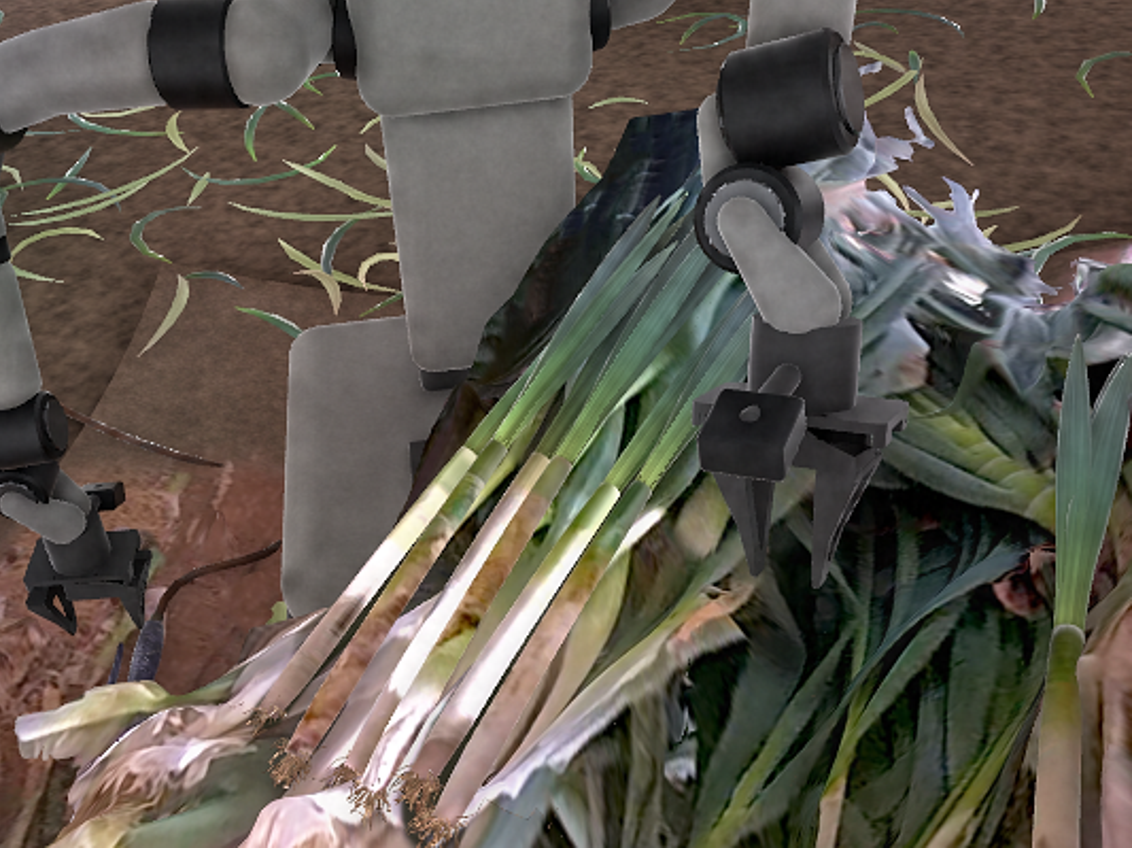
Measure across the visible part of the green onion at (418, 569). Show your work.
Actual span ≈ 53.3 cm
Opposite edges: (273, 780), (675, 201)
Apparent span = √((675 − 273)² + (780 − 201)²) = 705 px
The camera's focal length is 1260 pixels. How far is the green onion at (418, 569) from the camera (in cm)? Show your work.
Depth = focal length × actual span ÷ apparent span = 1260 × 53.3 ÷ 705 = 95.3 cm
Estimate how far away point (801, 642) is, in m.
0.848
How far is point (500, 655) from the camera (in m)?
0.819
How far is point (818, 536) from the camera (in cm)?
67.0
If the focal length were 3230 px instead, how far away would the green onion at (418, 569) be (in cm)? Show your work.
Depth = focal length × actual span ÷ apparent span = 3230 × 53.3 ÷ 705 = 244.2 cm
